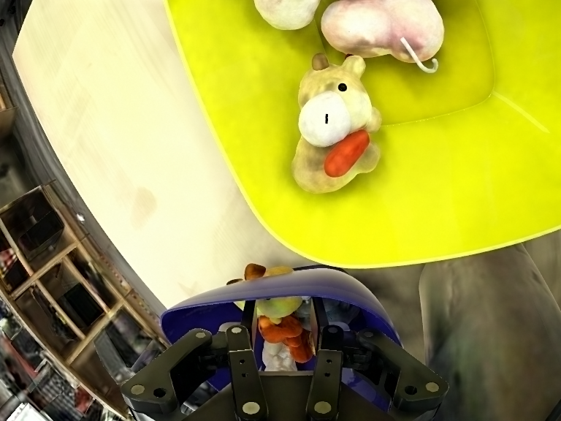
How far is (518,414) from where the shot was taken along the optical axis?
62 millimetres

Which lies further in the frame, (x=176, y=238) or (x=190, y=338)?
(x=176, y=238)

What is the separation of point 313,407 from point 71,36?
362mm

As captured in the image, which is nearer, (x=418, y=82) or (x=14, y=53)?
(x=418, y=82)

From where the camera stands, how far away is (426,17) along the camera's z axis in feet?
0.311

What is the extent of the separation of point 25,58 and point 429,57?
1.503ft

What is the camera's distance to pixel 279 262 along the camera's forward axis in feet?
0.809

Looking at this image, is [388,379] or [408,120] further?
[408,120]

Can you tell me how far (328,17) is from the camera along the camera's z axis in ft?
0.359

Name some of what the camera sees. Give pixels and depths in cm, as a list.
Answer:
- plush cow [324, 156]: 11.9 cm

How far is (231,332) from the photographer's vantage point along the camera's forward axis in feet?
0.440

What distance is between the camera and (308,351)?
231 millimetres

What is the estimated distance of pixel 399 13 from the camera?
9.9cm

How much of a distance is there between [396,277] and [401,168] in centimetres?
11.1

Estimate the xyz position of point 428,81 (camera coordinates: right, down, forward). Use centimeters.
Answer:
(9.0, -7.8, 14.1)

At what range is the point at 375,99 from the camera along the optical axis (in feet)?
0.515

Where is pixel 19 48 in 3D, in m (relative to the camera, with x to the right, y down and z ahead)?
(-0.369, -0.228, 0.223)

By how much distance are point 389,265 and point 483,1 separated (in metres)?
0.165
